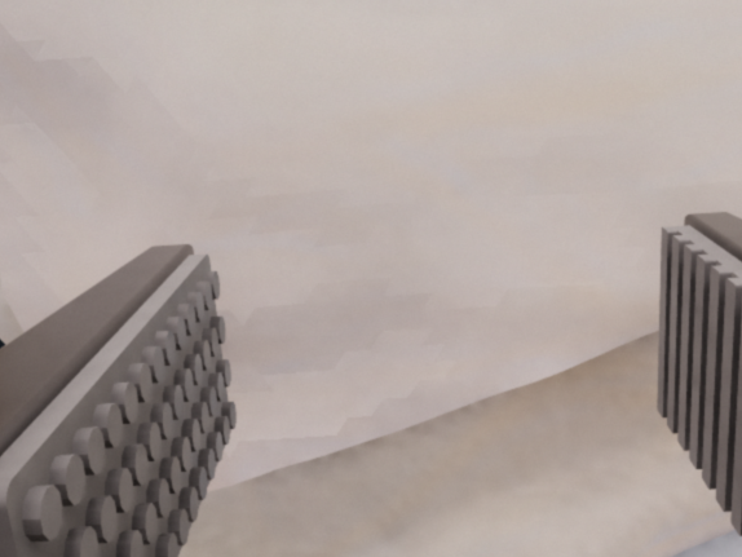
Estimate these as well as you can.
**Question:** how far point [727, 78] from gripper fingers
Reply in plain English.
**Answer:** 89 millimetres.

**Question:** Where does point [100, 136] sit relative to the end effector, in its frame, along all three axes? Reply in plain English.
**Answer:** 58 millimetres to the left, 15 millimetres up and 63 millimetres forward.

**Question:** Camera frame question: should the TCP go up or down to point at point [623, 358]? Reply in plain English.
**Answer:** The answer is down.

